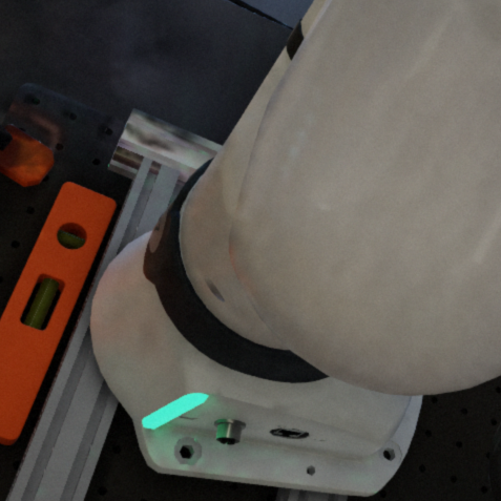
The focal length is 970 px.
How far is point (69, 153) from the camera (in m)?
0.648
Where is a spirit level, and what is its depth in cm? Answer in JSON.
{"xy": [5, 383], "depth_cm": 55.7}
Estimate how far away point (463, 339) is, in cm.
26.0
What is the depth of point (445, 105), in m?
0.242
